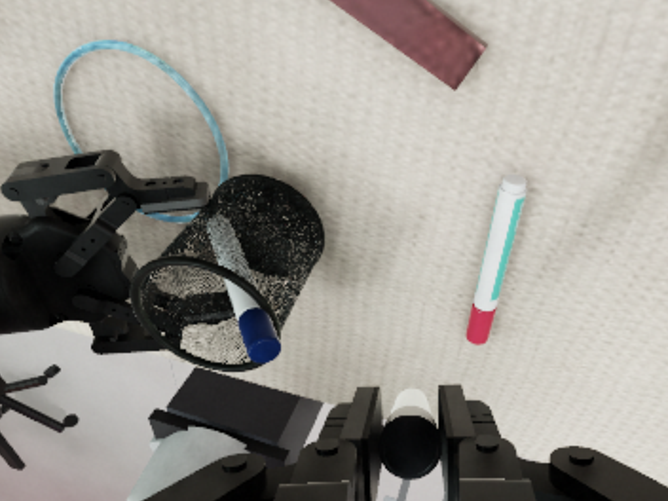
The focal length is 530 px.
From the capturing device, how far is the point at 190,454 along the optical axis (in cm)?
59.7

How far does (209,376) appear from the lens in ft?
2.207

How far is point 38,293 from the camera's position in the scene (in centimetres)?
36.2

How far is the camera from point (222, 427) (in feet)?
2.040

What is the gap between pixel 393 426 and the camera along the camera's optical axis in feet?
0.450

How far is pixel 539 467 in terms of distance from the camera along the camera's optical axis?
103mm

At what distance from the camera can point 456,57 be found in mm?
285

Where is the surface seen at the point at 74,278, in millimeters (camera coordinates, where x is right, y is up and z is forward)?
(-160, -22, 362)

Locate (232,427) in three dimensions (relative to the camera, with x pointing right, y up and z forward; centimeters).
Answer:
(-11.3, -21.1, 61.5)

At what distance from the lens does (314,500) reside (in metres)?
0.083
